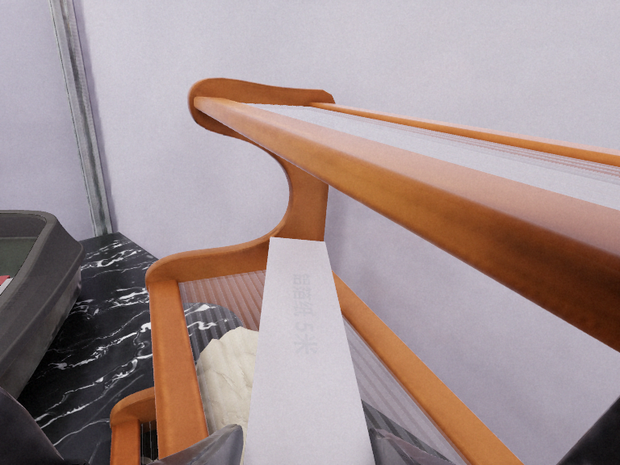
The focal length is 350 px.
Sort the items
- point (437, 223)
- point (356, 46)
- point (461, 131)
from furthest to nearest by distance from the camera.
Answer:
point (356, 46)
point (461, 131)
point (437, 223)

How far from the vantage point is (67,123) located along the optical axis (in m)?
0.65

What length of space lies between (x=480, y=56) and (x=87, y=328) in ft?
1.70

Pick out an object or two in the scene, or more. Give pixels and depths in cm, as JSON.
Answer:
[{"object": "pale grey box", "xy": [296, 333], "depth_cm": 16.2}]

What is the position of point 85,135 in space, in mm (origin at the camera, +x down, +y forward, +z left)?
(-183, 653, 422)

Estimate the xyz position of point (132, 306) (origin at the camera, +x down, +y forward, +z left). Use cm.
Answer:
(10.6, 49.8, 25.4)

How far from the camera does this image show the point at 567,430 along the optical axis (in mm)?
269

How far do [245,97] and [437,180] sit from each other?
0.724 feet

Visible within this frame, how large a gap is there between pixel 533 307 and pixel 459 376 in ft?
0.32

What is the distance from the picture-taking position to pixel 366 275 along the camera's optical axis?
1.161 feet

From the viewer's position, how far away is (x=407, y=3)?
0.26 m

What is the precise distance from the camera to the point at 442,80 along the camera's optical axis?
0.26 meters

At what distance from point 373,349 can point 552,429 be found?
182 millimetres

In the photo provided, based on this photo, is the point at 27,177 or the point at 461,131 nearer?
the point at 461,131

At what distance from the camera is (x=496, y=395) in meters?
0.30

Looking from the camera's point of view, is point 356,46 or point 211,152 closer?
point 356,46

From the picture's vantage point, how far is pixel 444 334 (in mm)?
315

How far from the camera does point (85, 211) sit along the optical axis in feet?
2.35
